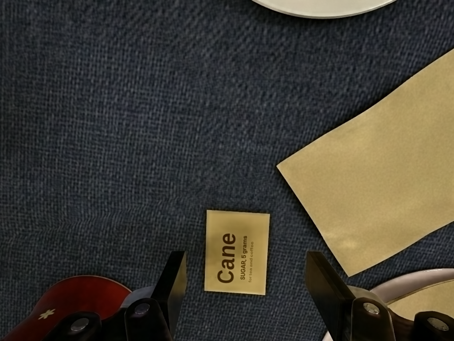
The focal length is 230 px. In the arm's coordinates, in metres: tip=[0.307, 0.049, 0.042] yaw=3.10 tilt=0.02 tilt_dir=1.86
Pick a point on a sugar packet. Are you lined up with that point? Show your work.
Sugar packet: pixel (248, 248)
Spot straight below the gripper: (241, 233)
Gap right in the picture ≈ 0.005 m
Gap up in the picture ≈ -0.012 m
Picture right, in the arm's axes = (cos(yaw), sin(yaw)) = (cos(3.10), sin(3.10)) = (-0.999, 0.042)
Picture up, in the arm's axes = (-sin(yaw), cos(yaw)) = (-0.042, -0.999)
Move = gap right × picture right + gap up × picture up = 0.005 × (-0.999, 0.042) + (-0.012) × (-0.042, -0.999) = (-0.004, 0.012) m
New position = tip + move = (0.307, 0.049) + (-0.004, 0.012) = (0.303, 0.061) m
Distance to move = √((-0.004)² + 0.012²) = 0.013 m
Lined up (within 0.02 m)? 0.013 < 0.02, so yes
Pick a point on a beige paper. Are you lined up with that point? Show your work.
Beige paper: pixel (371, 185)
Spot straight below the gripper: (241, 233)
Gap right in the picture ≈ 0.092 m
Gap up in the picture ≈ 0.036 m
Picture right, in the arm's axes = (cos(yaw), sin(yaw)) = (cos(3.10), sin(3.10)) = (-0.999, 0.042)
Picture up, in the arm's axes = (-sin(yaw), cos(yaw)) = (-0.042, -0.999)
Move = gap right × picture right + gap up × picture up = 0.092 × (-0.999, 0.042) + 0.036 × (-0.042, -0.999) = (-0.093, -0.032) m
New position = tip + move = (0.307, 0.049) + (-0.093, -0.032) = (0.214, 0.017) m
Distance to move = √((-0.093)² + (-0.032)²) = 0.098 m
Lined up (within 0.02 m)? 0.098 ≥ 0.02, so no
